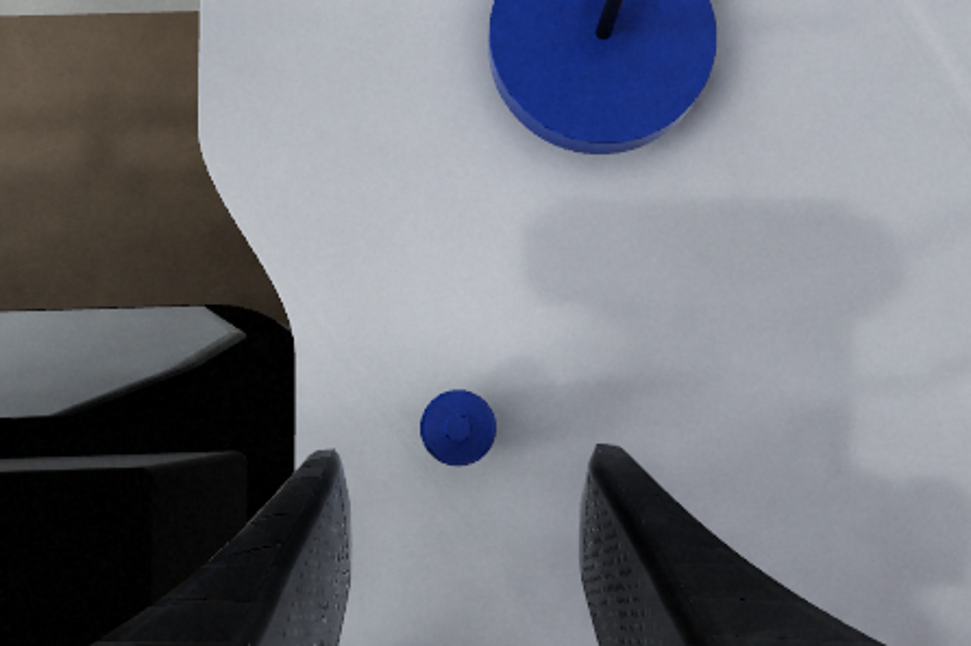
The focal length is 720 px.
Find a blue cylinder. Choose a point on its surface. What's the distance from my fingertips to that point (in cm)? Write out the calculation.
Where the fingertips would meet: at (467, 496), depth ≈ 12.1 cm
Blue cylinder: at (464, 438), depth ≈ 13.0 cm
Ahead = object depth - fingertip depth = 13.0 - 12.1 = 0.9 cm
Right of the fingertips ≈ -0.1 cm
Down from the fingertips ≈ -0.9 cm
Straight-line distance = sqrt(ahead^2 + right^2 + down^2) = sqrt(0.9^2 + (-0.1)^2 + (-0.9)^2) = 1.3 cm
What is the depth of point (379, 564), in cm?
17.3
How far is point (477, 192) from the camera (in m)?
0.18
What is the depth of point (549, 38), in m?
0.18
